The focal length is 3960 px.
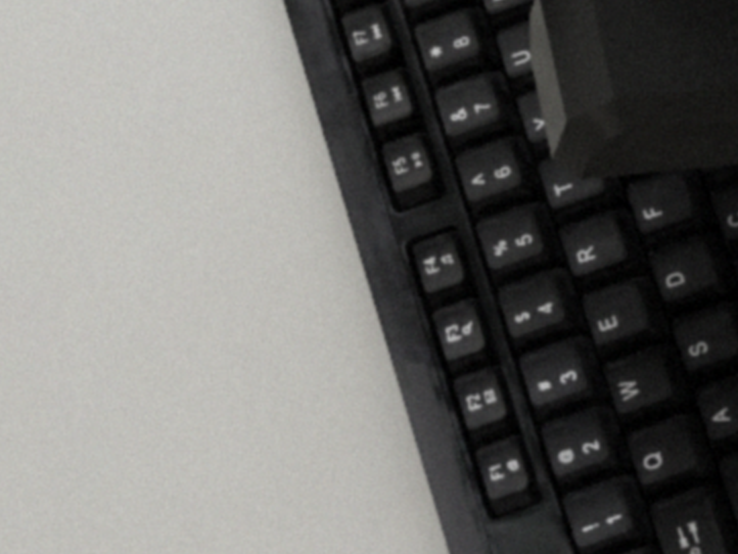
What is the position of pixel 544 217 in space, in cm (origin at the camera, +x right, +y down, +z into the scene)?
(4.4, -1.5, 98.5)

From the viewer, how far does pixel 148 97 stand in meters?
1.05

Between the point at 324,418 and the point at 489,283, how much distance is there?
2.29 inches

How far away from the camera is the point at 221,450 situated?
1.01m

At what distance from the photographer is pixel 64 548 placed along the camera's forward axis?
1.01 m

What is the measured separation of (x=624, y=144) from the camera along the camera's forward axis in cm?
87.0

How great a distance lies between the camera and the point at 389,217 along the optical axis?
1.00m

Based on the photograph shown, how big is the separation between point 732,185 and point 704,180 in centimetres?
1.2

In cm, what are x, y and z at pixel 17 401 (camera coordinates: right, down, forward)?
(-9.1, 3.2, 103.3)

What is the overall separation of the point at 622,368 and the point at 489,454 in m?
0.04

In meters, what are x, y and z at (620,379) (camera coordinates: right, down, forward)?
(0.061, 0.025, 0.961)

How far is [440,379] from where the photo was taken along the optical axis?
97.7cm

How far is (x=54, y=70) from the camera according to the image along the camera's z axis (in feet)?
3.49

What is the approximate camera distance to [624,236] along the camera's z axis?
97.5cm

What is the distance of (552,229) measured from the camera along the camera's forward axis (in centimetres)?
98.5
